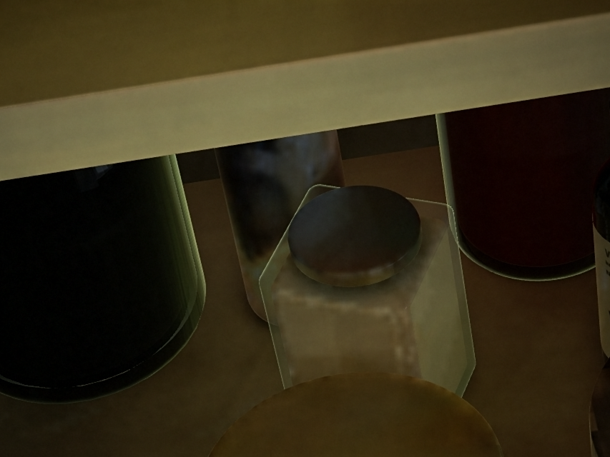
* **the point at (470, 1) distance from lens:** 0.414 meters
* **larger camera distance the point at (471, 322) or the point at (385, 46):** the point at (471, 322)
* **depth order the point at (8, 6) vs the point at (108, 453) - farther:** the point at (108, 453)
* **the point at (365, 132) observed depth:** 0.761 meters
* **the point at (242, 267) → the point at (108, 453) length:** 0.081 meters
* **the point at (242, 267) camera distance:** 0.697 meters
